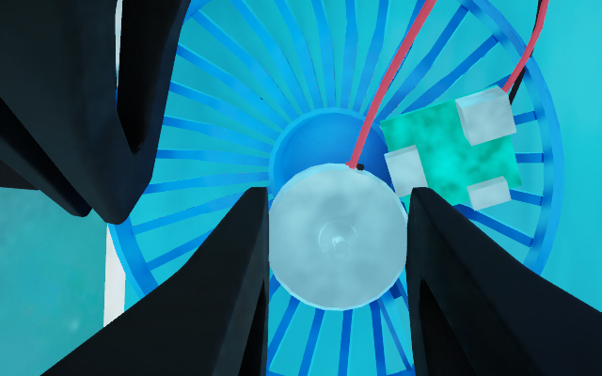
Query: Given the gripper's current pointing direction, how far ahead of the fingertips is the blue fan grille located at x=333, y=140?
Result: The blue fan grille located at x=333, y=140: 1.8in.
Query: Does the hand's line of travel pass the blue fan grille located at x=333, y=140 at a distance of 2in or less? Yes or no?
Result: Yes.
